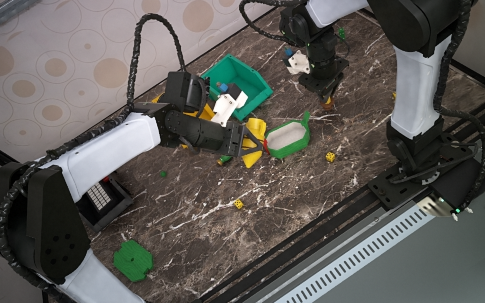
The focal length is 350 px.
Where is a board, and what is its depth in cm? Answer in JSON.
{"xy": [133, 271], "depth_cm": 81.0}
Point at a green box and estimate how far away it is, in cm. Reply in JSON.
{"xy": [294, 129], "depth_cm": 88.3}
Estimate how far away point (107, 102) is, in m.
1.187
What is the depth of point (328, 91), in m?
0.771
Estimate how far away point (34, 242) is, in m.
0.395
